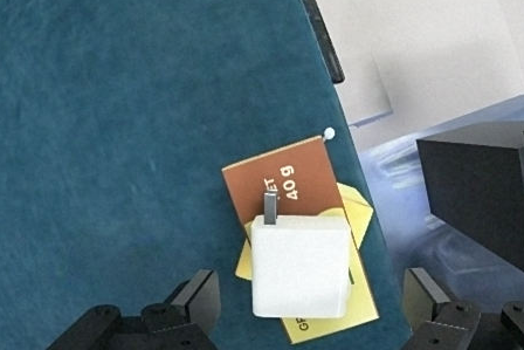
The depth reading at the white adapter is 7 in.
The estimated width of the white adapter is 2 in.
